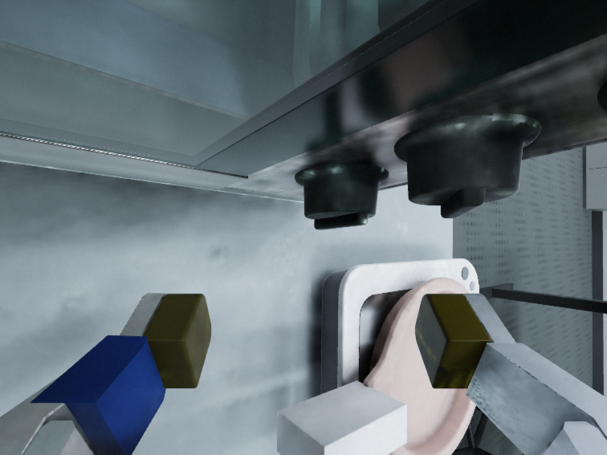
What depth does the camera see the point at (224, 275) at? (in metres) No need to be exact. 0.19 metres
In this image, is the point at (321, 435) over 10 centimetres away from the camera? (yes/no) Yes
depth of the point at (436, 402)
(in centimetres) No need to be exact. 26 centimetres
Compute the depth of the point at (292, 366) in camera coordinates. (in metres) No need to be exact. 0.22 metres
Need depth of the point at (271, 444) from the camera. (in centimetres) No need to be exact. 21 centimetres
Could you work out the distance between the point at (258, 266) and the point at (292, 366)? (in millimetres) 73 millimetres
